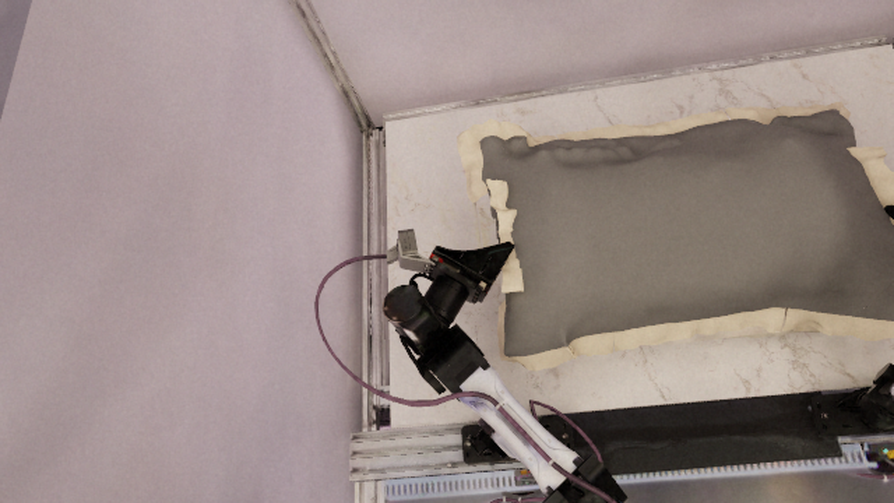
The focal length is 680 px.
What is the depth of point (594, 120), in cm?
148.8
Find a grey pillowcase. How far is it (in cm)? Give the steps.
Pixel: (694, 254)
Edges: (514, 245), (885, 211)
Size in the image = sqrt((885 - 514)^2 + (245 - 211)^2) = 373 px
Real size: about 57.3 cm
Distance = focal length * real size / size in the image = 680 * 57.3 / 373 = 104.5 cm
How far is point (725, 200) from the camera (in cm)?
101.9
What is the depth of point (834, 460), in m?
1.148
